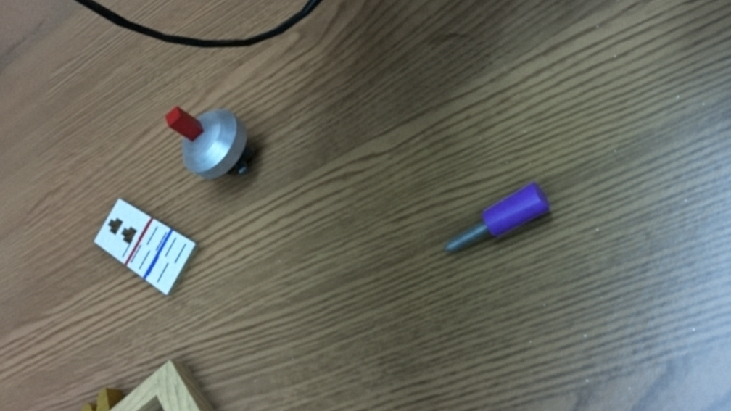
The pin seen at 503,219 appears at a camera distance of 23.9 cm.
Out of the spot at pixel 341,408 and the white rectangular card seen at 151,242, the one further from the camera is the white rectangular card seen at 151,242.
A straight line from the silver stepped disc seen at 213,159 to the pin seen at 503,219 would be 17.8 cm long.
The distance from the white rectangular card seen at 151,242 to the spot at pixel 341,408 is 18.9 cm.
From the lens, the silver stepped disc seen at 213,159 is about 33.0 cm away.
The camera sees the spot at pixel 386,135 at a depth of 31.1 cm.
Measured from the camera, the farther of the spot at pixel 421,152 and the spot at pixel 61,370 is the spot at pixel 61,370.
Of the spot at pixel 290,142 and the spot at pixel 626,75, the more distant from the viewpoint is the spot at pixel 290,142.
